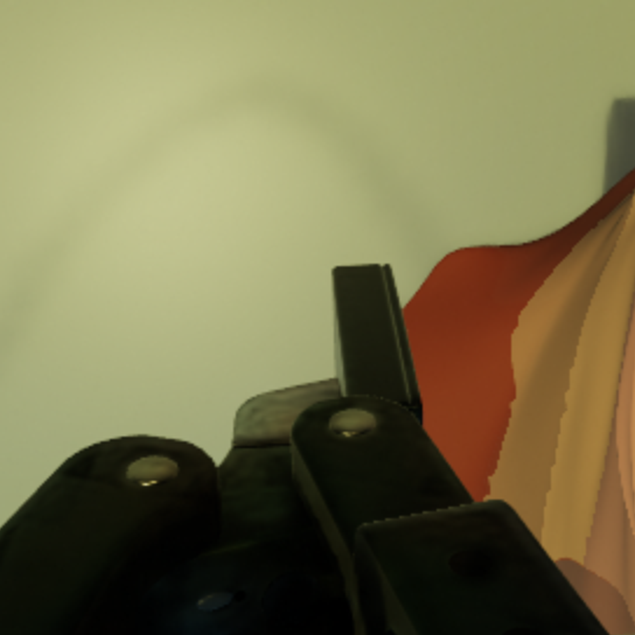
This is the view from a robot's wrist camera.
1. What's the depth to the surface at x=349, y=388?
About 13.6 cm.
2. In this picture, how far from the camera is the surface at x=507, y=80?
About 28.2 cm.
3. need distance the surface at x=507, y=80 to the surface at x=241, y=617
About 18.4 cm.
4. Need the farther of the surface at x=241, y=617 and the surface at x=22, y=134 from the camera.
The surface at x=22, y=134.
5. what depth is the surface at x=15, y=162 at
About 30.1 cm.
